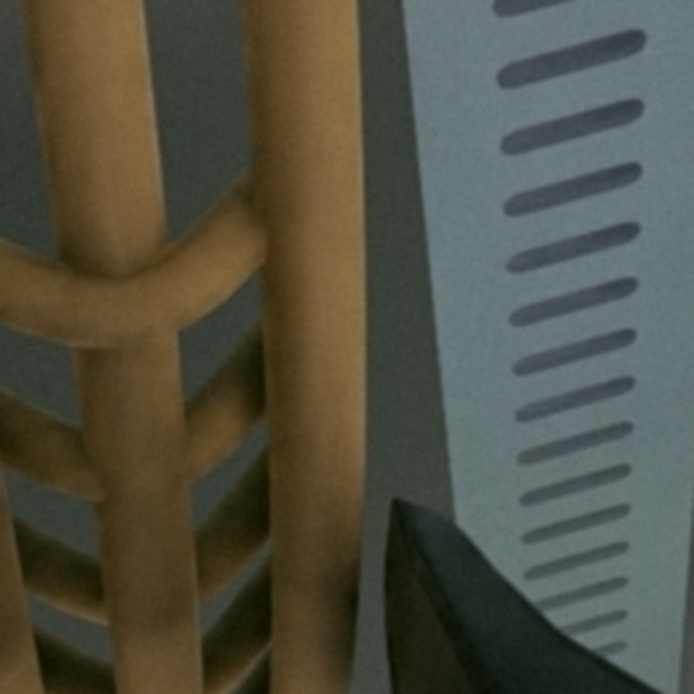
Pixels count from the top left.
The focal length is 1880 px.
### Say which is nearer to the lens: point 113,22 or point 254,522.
Point 113,22.

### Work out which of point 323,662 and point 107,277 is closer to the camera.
Point 107,277.

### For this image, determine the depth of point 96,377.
0.114m.

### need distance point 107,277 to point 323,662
0.042m.

